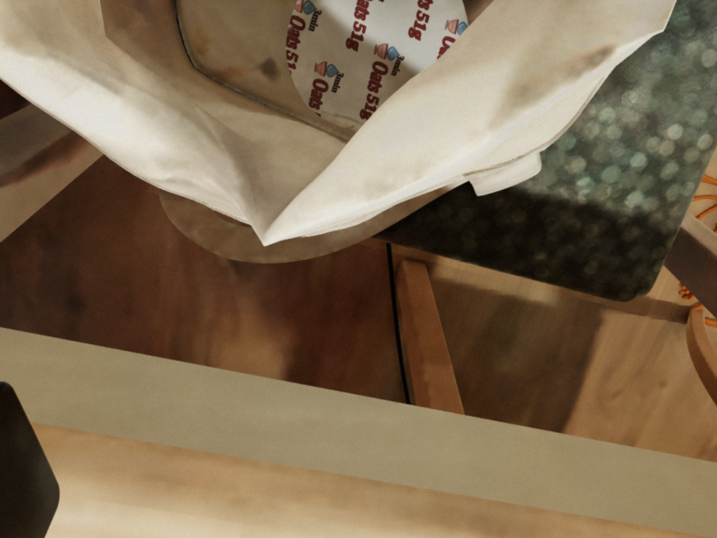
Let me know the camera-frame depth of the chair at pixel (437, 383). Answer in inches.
28.8 in

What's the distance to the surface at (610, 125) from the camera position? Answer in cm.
45.5 cm

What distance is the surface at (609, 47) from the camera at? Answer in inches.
7.3 in

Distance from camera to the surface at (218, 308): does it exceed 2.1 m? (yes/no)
No

